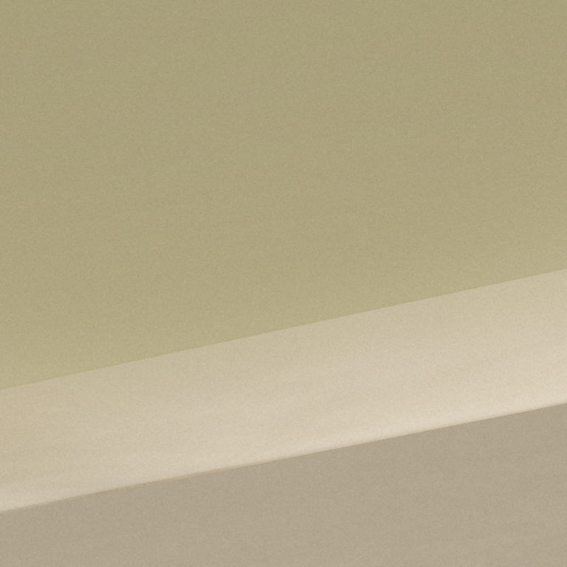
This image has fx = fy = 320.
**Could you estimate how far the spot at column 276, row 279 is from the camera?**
12.9cm

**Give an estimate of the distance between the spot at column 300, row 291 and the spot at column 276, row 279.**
1.6cm

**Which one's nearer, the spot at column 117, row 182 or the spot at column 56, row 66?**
The spot at column 56, row 66

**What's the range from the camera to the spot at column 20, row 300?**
11.4cm

